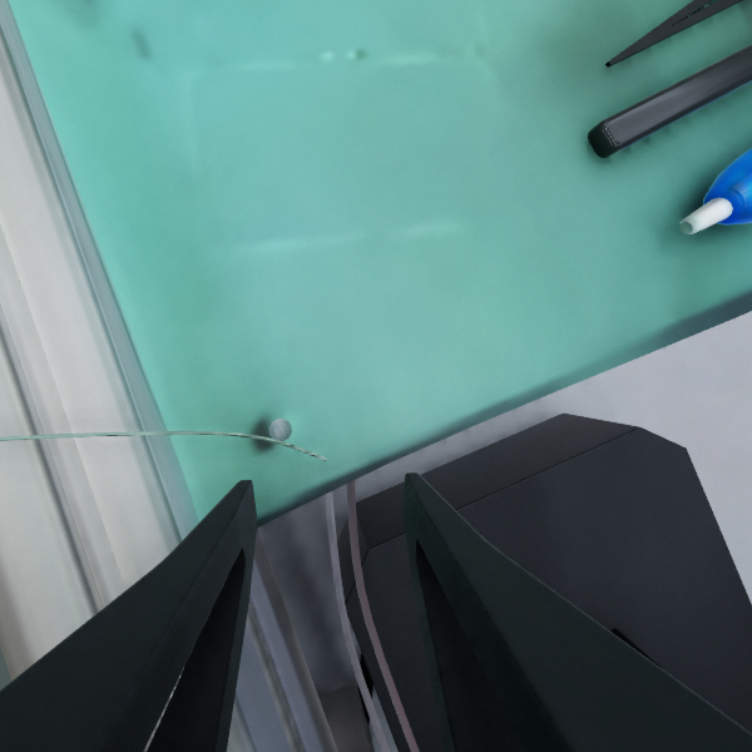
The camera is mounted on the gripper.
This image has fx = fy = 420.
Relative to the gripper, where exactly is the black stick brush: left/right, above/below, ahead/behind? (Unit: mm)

right: 156; up: 109; forward: 95

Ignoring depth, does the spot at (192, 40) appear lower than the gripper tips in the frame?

no

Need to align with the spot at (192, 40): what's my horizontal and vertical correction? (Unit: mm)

left: 45; up: 114

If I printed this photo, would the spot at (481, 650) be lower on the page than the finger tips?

yes

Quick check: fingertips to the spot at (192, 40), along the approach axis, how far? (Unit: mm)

97

